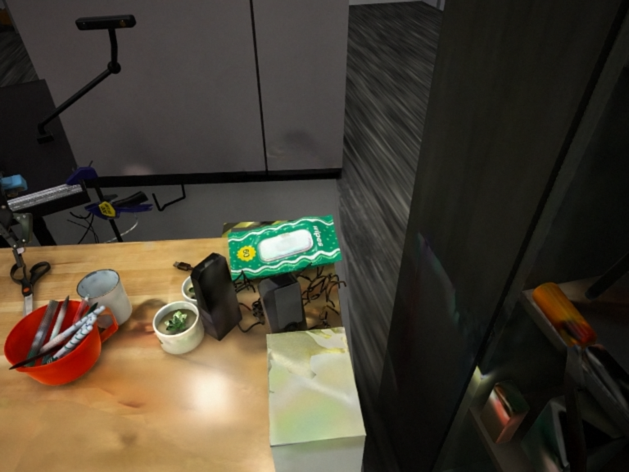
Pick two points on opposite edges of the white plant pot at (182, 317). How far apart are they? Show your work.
Actual span ≈ 9.6 cm
Edge pixels: (170, 303), (186, 352)
Apparent span = √((186 − 170)² + (352 − 303)²) = 52 px
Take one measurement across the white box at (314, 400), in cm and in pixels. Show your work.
Actual span ≈ 11.2 cm
Edge pixels: (268, 402), (358, 399)
Apparent span = √((358 − 268)² + (402 − 399)²) = 90 px
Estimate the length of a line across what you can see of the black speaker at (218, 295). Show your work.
Actual span ≈ 7.2 cm
Edge pixels: (197, 301), (234, 291)
Apparent span = √((234 − 197)² + (301 − 291)²) = 38 px
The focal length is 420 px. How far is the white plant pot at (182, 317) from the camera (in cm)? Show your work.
Depth = focal length × actual span ÷ apparent span = 420 × 9.6 ÷ 52 = 77.5 cm
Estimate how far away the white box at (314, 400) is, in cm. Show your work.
Depth = focal length × actual span ÷ apparent span = 420 × 11.2 ÷ 90 = 52.3 cm
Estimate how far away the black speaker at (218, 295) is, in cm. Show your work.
Depth = focal length × actual span ÷ apparent span = 420 × 7.2 ÷ 38 = 79.6 cm
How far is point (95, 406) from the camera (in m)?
0.690
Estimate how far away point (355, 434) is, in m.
0.492
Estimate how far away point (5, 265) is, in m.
0.950
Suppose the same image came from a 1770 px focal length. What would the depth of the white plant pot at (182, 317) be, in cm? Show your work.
Depth = focal length × actual span ÷ apparent span = 1770 × 9.6 ÷ 52 = 326.8 cm
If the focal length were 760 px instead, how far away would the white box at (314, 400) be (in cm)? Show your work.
Depth = focal length × actual span ÷ apparent span = 760 × 11.2 ÷ 90 = 94.6 cm
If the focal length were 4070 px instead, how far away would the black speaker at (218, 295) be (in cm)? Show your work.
Depth = focal length × actual span ÷ apparent span = 4070 × 7.2 ÷ 38 = 771.2 cm
